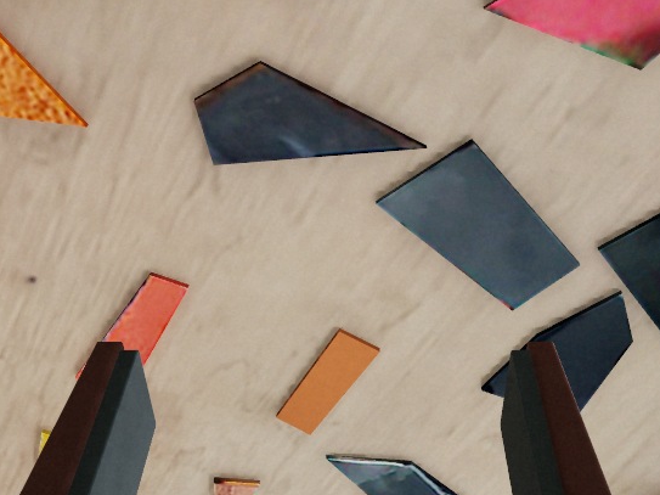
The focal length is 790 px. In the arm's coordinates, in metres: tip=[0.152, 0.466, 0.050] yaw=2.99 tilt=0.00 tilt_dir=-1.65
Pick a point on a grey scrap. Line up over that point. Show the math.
Grey scrap: at (438, 211)
Spot straight below the gripper: (342, 115)
Gap right in the picture ≈ 0.029 m
Gap up in the picture ≈ -0.033 m
Picture right, in the arm's axes = (cos(yaw), sin(yaw)) = (cos(2.99), sin(2.99)) = (-0.989, 0.151)
Picture up, in the arm's axes = (-sin(yaw), cos(yaw)) = (-0.151, -0.989)
Move = gap right * picture right + gap up * picture up = 0.029 * (-0.989, 0.151) + (-0.033) * (-0.151, -0.989) = (-0.024, 0.037) m
New position = tip + move = (0.152, 0.466) + (-0.024, 0.037) = (0.128, 0.503) m
Distance to move = sqrt((-0.024)^2 + 0.037^2) = 0.044 m
Lined up before moving (within 0.02 m)? 0.044 >= 0.02, so no
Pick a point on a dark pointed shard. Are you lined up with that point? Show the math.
Dark pointed shard: at (231, 116)
Spot straight below the gripper: (342, 115)
Gap right in the picture ≈ -0.032 m
Gap up in the picture ≈ 0.000 m
Picture right, in the arm's axes = (cos(yaw), sin(yaw)) = (cos(2.99), sin(2.99)) = (-0.989, 0.151)
Picture up, in the arm's axes = (-sin(yaw), cos(yaw)) = (-0.151, -0.989)
Move = gap right * picture right + gap up * picture up = -0.032 * (-0.989, 0.151) + 0.000 * (-0.151, -0.989) = (0.032, -0.005) m
New position = tip + move = (0.152, 0.466) + (0.032, -0.005) = (0.184, 0.461) m
Distance to move = sqrt(0.032^2 + (-0.005)^2) = 0.032 m
Lined up (within 0.02 m)? 0.032 >= 0.02, so no
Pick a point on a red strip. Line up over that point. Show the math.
Red strip: at (153, 310)
Spot straight below the gripper: (342, 115)
Gap right in the picture ≈ -0.066 m
Gap up in the picture ≈ -0.074 m
Picture right, in the arm's axes = (cos(yaw), sin(yaw)) = (cos(2.99), sin(2.99)) = (-0.989, 0.151)
Picture up, in the arm's axes = (-sin(yaw), cos(yaw)) = (-0.151, -0.989)
Move = gap right * picture right + gap up * picture up = -0.066 * (-0.989, 0.151) + (-0.074) * (-0.151, -0.989) = (0.076, 0.063) m
New position = tip + move = (0.152, 0.466) + (0.076, 0.063) = (0.228, 0.529) m
Distance to move = sqrt(0.076^2 + 0.063^2) = 0.099 m
Lined up before moving (within 0.02 m)? 0.099 >= 0.02, so no
